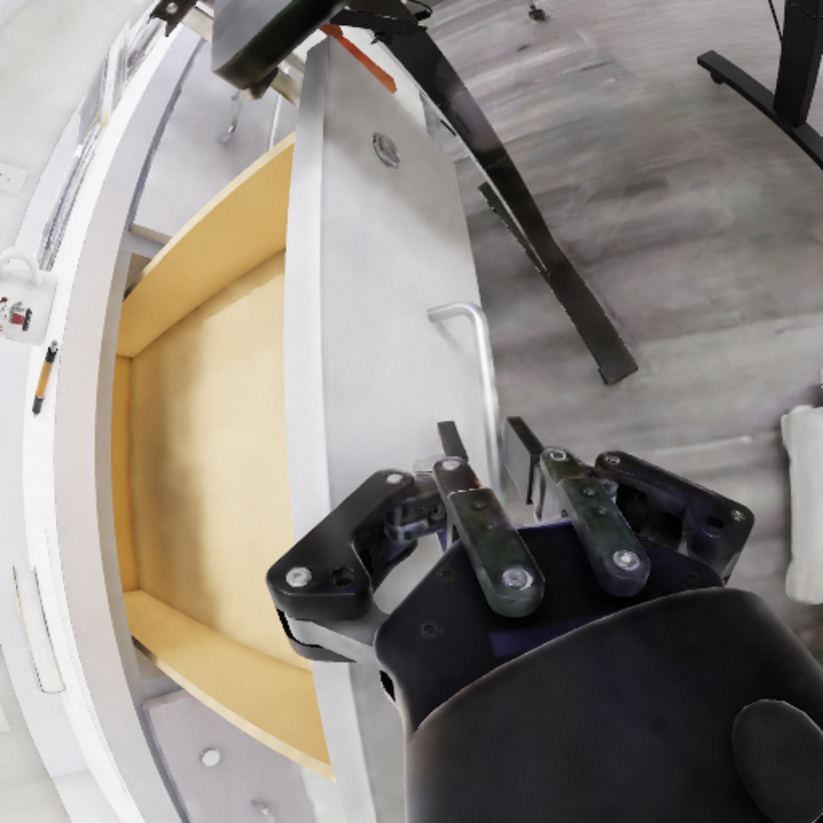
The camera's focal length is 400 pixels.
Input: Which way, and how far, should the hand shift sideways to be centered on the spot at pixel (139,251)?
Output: Estimate: 0.30 m to the left.
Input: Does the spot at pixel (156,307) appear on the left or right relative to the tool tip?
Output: Left for the spot at pixel (156,307).
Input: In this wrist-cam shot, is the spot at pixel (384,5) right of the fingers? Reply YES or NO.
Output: NO
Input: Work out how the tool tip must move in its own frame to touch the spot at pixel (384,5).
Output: Move 0.04 m to the left, 0.34 m up and 0.20 m forward.
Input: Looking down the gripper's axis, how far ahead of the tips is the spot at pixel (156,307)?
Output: Around 0.26 m forward.
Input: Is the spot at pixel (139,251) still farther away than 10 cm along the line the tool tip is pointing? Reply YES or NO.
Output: YES
